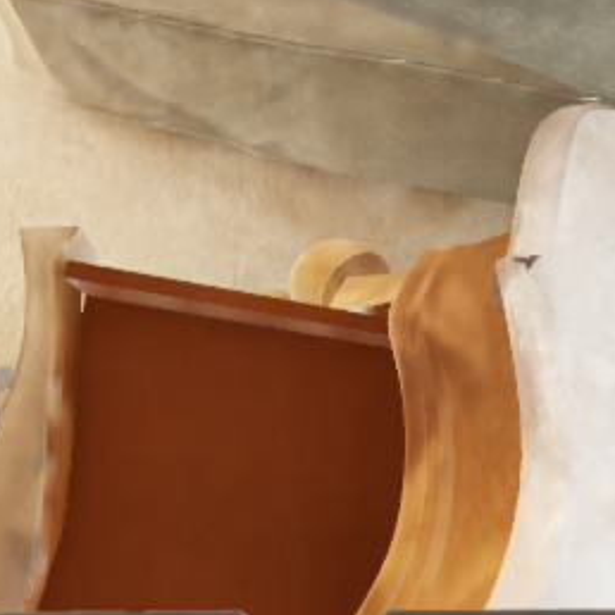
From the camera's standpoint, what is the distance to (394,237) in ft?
2.501

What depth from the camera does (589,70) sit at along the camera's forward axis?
0.172 m

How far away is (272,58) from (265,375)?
323 mm

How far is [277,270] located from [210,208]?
3.67 inches

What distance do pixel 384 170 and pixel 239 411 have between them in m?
0.422

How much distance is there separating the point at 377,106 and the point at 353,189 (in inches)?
4.75

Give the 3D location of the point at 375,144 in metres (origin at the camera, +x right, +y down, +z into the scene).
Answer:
(0.066, -0.163, 0.705)

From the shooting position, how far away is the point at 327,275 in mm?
424

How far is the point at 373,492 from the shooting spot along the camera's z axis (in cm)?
40.2

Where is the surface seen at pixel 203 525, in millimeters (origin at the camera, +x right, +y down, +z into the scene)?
(-56, 116, 383)

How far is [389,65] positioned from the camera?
1.985 feet

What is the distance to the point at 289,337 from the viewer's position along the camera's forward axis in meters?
0.399

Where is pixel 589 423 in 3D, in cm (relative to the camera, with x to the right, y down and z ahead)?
(7.2, 2.9, 18.6)

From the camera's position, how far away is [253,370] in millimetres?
394

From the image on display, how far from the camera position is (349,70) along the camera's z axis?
612 mm

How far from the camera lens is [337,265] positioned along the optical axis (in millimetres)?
422

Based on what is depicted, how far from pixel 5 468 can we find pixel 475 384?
19.0cm
